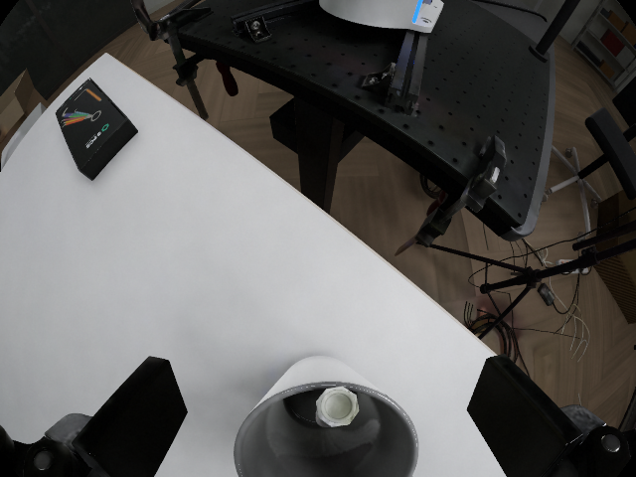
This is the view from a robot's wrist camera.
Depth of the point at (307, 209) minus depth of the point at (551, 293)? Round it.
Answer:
-66 cm
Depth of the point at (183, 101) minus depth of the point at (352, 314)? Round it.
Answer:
100 cm
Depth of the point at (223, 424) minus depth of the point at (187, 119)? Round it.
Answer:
-10 cm
